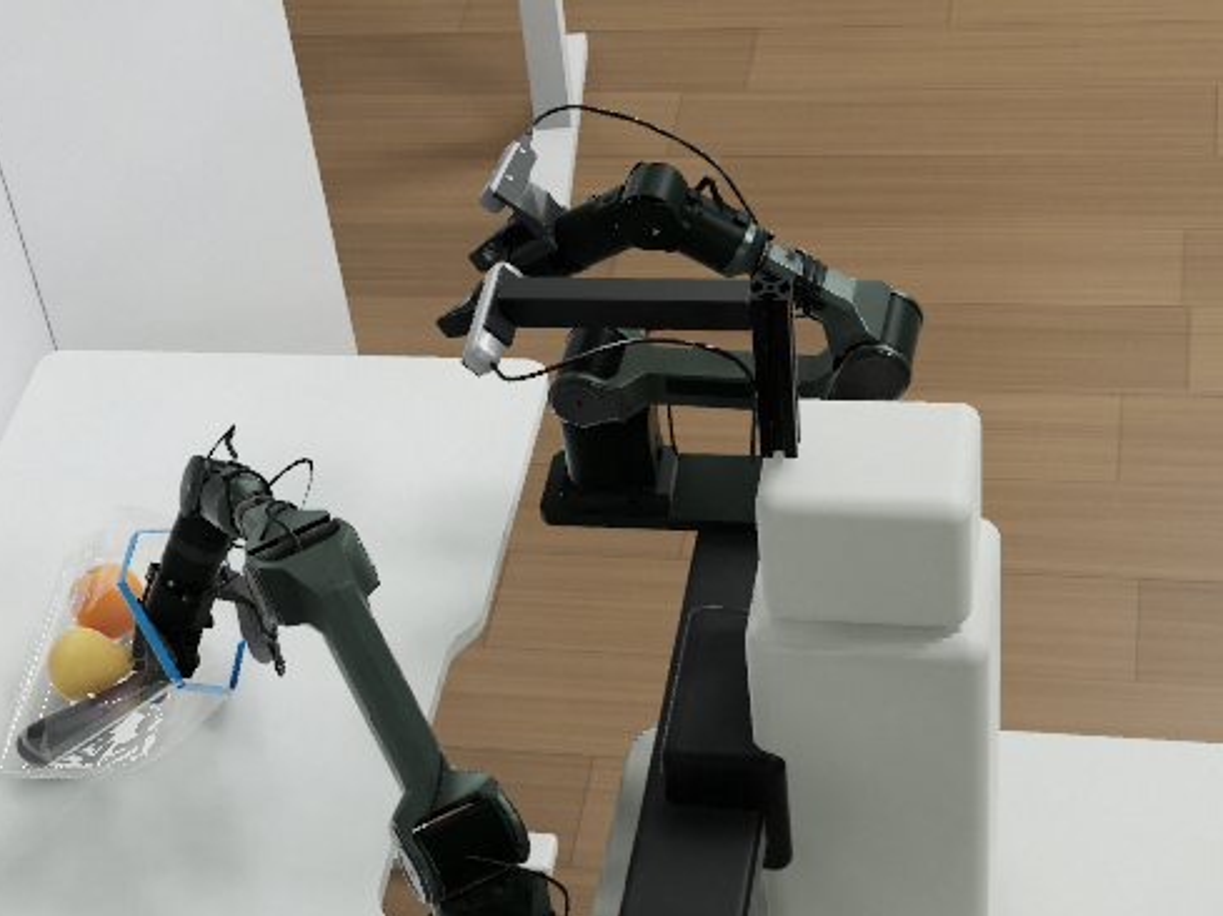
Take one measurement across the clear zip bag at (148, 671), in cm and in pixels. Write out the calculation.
True span ≈ 20.7 cm
Edge pixels: (37, 633), (227, 698)
Apparent span = √((227 − 37)² + (698 − 633)²) = 201 px
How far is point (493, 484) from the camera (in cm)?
279.8
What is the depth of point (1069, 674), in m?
3.452
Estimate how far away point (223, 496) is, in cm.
243.0
